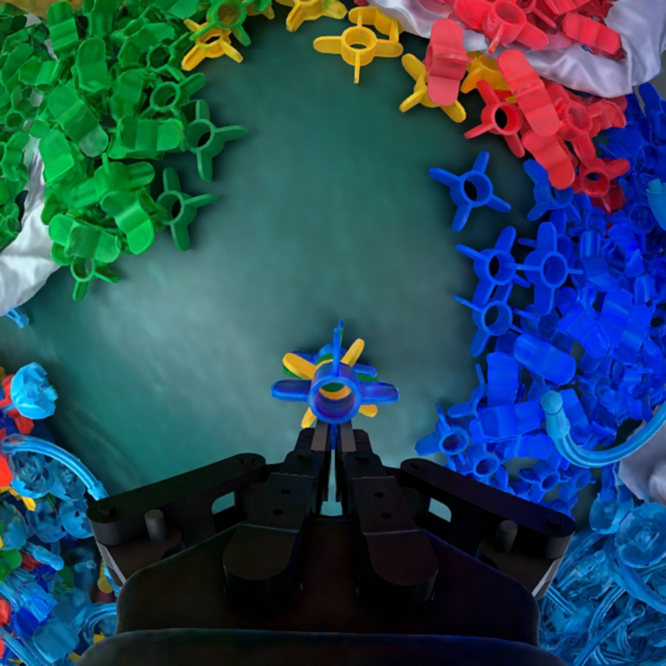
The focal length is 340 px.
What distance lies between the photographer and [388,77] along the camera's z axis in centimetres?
17.5

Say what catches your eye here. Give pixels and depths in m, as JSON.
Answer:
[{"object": "blue connector", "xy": [323, 403], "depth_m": 0.150}, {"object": "red connectors", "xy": [564, 122], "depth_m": 0.143}, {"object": "yellow connector", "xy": [391, 50], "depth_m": 0.161}, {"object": "green connector", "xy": [239, 5], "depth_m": 0.135}]

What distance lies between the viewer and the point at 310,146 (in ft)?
0.619

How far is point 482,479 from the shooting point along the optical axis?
0.224m

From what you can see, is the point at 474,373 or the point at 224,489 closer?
the point at 224,489

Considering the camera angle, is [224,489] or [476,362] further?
[476,362]

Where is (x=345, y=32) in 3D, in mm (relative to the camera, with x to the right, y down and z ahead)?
(8, -183, 150)

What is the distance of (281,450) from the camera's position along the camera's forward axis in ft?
0.791

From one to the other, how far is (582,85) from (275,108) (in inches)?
7.91

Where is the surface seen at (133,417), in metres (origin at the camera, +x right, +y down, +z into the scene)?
(-0.162, 0.069, 0.239)

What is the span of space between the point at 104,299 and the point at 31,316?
98 mm

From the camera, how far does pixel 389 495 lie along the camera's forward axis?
0.251 ft

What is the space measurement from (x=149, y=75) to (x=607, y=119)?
294 millimetres

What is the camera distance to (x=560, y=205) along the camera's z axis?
0.173 m

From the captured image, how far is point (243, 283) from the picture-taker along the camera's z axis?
21.1 centimetres

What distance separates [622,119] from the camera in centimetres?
12.6

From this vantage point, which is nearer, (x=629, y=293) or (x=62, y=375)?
(x=629, y=293)

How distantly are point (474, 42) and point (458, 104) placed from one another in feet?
0.150
